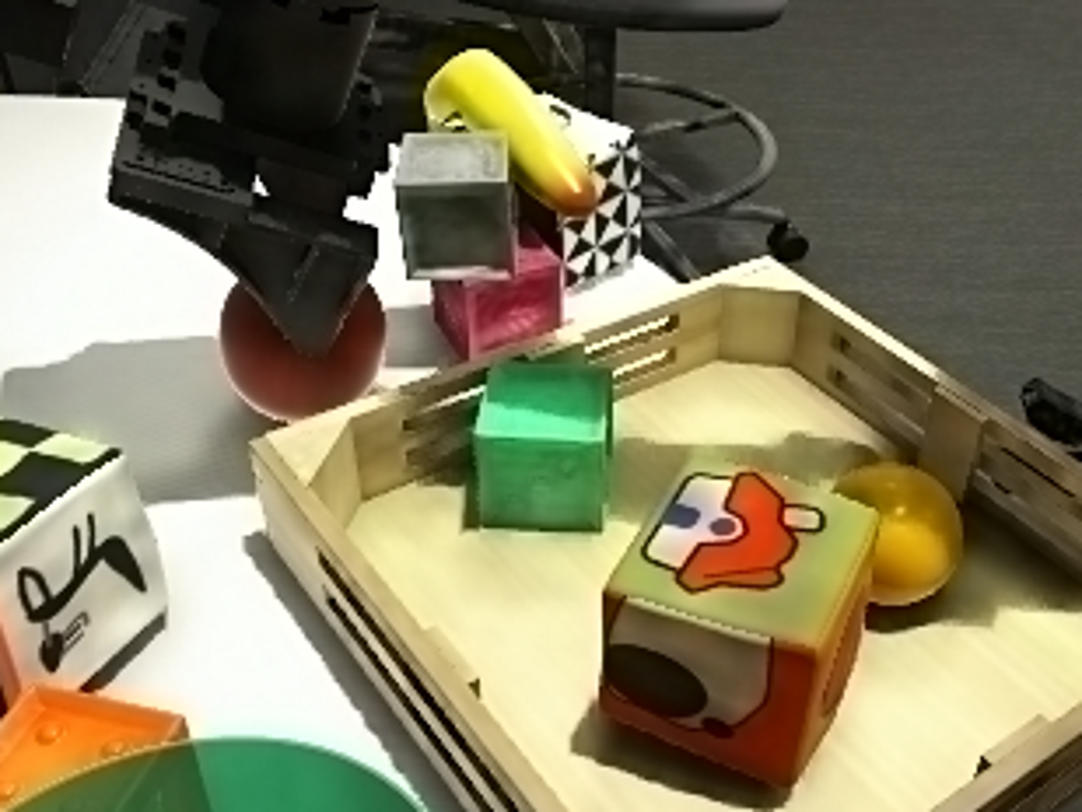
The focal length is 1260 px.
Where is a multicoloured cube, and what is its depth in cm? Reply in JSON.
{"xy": [751, 617], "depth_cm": 41.3}
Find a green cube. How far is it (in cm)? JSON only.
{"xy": [562, 453], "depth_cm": 53.1}
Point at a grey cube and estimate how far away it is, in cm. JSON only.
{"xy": [442, 225], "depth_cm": 60.5}
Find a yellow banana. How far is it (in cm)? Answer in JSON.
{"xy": [477, 78], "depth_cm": 66.5}
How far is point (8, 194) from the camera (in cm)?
76.8
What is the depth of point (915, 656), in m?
0.510
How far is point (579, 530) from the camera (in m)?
0.552
